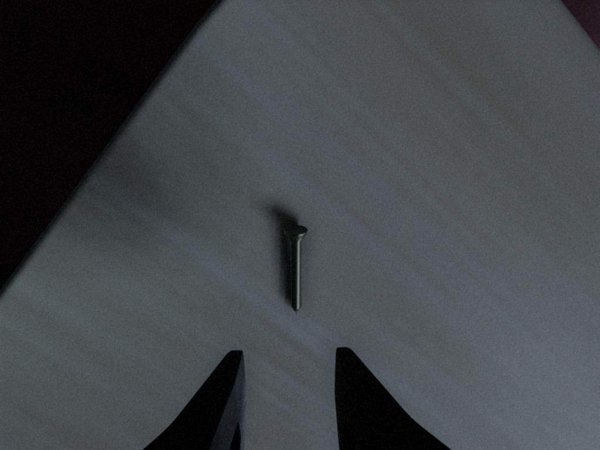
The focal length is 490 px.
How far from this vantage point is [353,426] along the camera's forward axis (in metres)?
0.08

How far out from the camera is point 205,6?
0.53m

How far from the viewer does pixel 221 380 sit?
0.09 m

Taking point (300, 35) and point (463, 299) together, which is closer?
point (300, 35)

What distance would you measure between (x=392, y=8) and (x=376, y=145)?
32 millimetres

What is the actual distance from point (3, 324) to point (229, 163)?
2.92 inches

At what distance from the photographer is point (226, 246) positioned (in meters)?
0.13

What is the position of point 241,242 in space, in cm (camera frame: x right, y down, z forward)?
(-1.5, 0.5, 12.7)

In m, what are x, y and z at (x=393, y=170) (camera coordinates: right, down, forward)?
(0.024, -0.014, 0.124)

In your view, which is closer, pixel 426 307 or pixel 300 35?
pixel 300 35

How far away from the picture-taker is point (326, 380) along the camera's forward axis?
14.4 cm

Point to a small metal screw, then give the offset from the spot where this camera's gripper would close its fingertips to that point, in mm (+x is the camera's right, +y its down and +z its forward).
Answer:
(297, 234), offset (2, -30, 11)

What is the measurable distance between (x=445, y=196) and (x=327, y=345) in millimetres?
53

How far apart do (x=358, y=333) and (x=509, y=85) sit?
0.252ft

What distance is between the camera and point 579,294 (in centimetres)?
14.2

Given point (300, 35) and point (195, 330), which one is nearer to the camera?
point (300, 35)

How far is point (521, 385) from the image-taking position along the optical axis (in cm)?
15.1

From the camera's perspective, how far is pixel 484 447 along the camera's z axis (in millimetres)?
158
